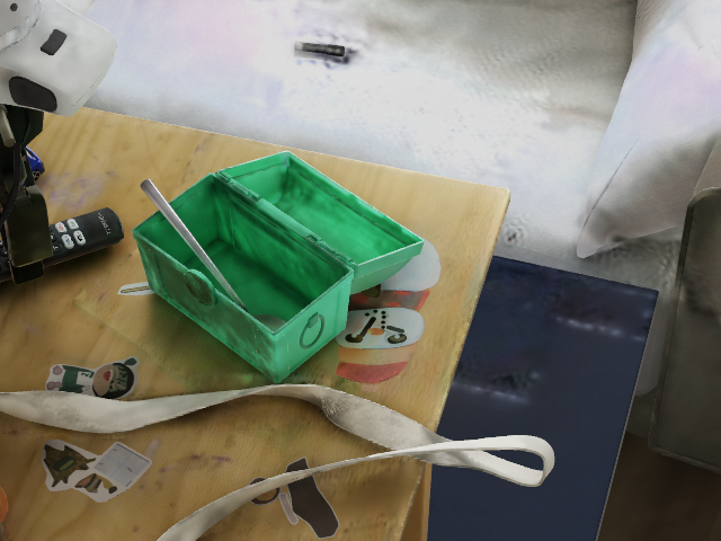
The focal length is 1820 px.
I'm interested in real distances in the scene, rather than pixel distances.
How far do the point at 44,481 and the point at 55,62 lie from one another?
0.272 m

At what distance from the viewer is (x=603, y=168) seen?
6.988 feet

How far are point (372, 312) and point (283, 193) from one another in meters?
0.127

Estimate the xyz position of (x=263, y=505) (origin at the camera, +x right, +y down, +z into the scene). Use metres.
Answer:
(-0.062, 0.150, 1.160)

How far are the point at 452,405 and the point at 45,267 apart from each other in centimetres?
67.5

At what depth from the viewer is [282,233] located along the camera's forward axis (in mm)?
1246

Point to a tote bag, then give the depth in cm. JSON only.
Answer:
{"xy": [110, 417], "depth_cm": 120.0}

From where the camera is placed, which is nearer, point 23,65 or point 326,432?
point 23,65

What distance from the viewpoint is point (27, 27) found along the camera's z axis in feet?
3.635

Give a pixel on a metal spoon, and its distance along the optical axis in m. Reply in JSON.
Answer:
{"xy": [159, 200], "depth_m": 1.244}

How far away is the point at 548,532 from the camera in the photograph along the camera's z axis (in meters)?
1.771

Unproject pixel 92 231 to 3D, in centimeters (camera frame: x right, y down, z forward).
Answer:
(-19.1, -2.8, 130.1)

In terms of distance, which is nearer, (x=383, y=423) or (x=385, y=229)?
(x=383, y=423)

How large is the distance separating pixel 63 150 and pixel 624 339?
0.767m

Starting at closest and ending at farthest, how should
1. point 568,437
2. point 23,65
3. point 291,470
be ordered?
point 23,65 < point 291,470 < point 568,437

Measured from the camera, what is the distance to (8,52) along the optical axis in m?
1.101

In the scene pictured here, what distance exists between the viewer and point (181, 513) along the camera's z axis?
1.157m

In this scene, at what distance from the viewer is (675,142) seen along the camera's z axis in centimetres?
207.6

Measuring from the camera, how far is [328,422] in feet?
3.949
